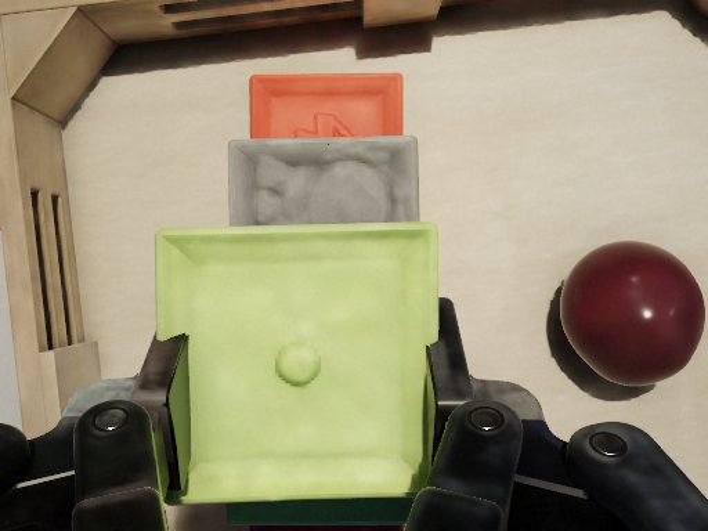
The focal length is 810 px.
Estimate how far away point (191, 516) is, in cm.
32.9
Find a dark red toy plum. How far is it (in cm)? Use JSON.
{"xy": [611, 317], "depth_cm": 28.6}
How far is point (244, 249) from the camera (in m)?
0.15
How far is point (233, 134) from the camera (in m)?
0.33
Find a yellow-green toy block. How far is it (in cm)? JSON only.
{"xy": [285, 367], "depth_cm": 15.5}
